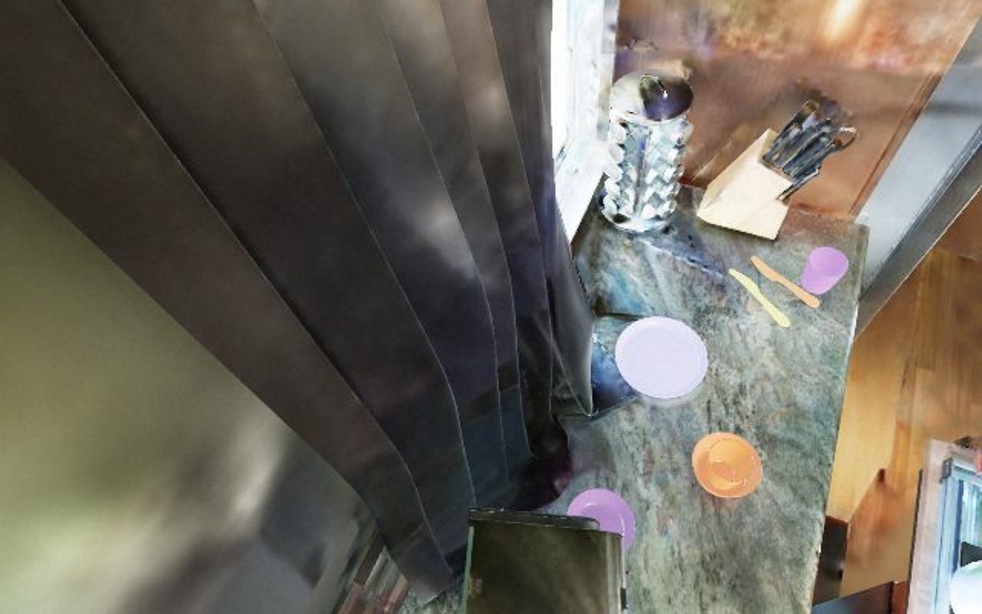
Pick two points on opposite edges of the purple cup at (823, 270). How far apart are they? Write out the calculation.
True span ≈ 8.0 cm
Edge pixels: (808, 255), (835, 282)
Apparent span = sqrt((835 - 808)^2 + (282 - 255)^2) = 38 px
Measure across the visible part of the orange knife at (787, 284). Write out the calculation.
True span ≈ 16.6 cm
Edge pixels: (752, 260), (817, 305)
Apparent span = sqrt((817 - 752)^2 + (305 - 260)^2) = 79 px
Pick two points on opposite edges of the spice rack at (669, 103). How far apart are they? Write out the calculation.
True span ≈ 36.6 cm
Edge pixels: (637, 233), (654, 69)
Apparent span = sqrt((654 - 637)^2 + (233 - 69)^2) = 165 px
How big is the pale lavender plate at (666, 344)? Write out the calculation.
True span ≈ 18.5 cm
Edge pixels: (615, 356), (707, 356)
Apparent span = 707 - 615 = 92 px
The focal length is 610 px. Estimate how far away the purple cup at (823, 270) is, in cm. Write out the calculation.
Depth = focal length * true span / apparent span = 610 * 8.0 / 38 = 128.4 cm
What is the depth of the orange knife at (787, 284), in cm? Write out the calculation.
Depth = focal length * true span / apparent span = 610 * 16.6 / 79 = 128.2 cm
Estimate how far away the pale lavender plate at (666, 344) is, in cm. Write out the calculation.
Depth = focal length * true span / apparent span = 610 * 18.5 / 92 = 122.7 cm
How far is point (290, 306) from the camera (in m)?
0.457
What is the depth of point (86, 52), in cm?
22.8
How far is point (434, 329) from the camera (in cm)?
68.4
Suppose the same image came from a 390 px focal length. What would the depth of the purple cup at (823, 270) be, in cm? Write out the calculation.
Depth = focal length * true span / apparent span = 390 * 8.0 / 38 = 82.1 cm
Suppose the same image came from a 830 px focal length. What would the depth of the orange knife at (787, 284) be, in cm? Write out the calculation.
Depth = focal length * true span / apparent span = 830 * 16.6 / 79 = 174.4 cm
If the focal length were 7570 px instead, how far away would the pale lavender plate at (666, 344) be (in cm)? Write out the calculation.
Depth = focal length * true span / apparent span = 7570 * 18.5 / 92 = 1522.2 cm
